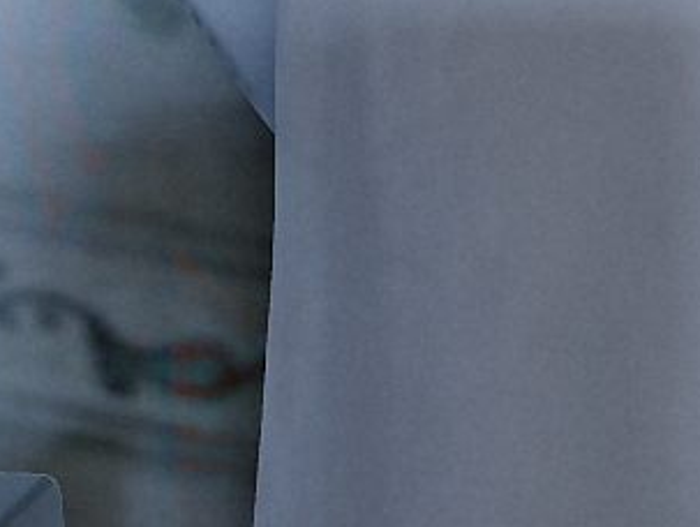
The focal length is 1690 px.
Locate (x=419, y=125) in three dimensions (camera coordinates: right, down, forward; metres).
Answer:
(0.004, -0.009, 0.107)

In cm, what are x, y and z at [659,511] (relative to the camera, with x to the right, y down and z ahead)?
(1.9, 1.5, 10.4)

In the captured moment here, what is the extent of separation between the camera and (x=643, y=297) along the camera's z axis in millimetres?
104

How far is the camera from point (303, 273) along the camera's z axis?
0.373 ft

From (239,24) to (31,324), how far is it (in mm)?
29

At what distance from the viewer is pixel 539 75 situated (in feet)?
0.34

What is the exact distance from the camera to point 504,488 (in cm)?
10.5

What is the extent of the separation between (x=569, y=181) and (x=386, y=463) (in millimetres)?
22

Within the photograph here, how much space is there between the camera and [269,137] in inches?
5.13

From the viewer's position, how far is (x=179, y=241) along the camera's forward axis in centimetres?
13.2

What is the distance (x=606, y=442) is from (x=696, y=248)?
0.043 ft

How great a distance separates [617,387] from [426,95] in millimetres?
22

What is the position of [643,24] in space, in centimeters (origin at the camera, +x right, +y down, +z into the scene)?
(1.8, -1.5, 10.4)

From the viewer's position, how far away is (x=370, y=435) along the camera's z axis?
10.9 centimetres

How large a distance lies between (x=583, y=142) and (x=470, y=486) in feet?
0.07

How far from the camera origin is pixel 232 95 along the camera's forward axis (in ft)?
0.43

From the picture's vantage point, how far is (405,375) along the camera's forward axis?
108mm
